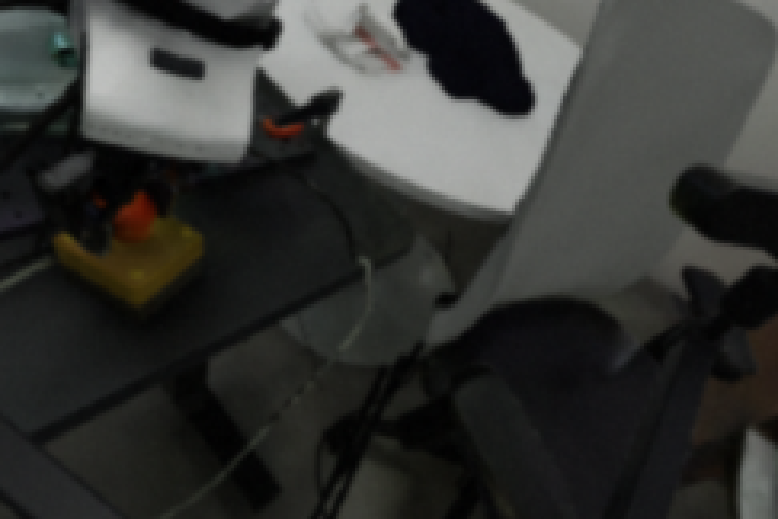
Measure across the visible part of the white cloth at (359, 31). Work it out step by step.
Real span ≈ 11.3 cm
Endpoints: (334, 57), (380, 11)
Span in pixels = √((380 − 334)² + (57 − 11)²) = 65 px
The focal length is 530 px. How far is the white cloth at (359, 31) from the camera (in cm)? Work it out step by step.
Distance = focal length × real span ÷ span in pixels = 530 × 11.3 ÷ 65 = 92.1 cm
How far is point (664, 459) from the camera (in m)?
0.27
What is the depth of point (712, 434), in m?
1.55
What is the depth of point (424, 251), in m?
1.75
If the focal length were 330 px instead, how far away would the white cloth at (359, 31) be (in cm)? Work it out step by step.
Distance = focal length × real span ÷ span in pixels = 330 × 11.3 ÷ 65 = 57.4 cm
